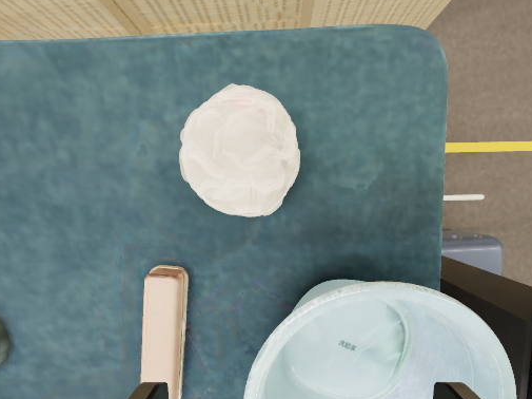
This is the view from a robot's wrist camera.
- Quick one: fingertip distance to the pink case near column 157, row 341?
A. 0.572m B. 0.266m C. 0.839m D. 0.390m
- B. 0.266m
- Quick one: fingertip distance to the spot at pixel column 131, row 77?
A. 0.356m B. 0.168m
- A. 0.356m
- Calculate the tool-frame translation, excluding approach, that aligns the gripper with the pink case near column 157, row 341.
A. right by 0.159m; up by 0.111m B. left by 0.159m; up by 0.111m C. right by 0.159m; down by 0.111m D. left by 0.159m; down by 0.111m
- D. left by 0.159m; down by 0.111m
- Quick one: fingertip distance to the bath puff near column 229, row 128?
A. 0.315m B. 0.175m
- B. 0.175m
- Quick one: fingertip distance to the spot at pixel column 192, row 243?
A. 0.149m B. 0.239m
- B. 0.239m
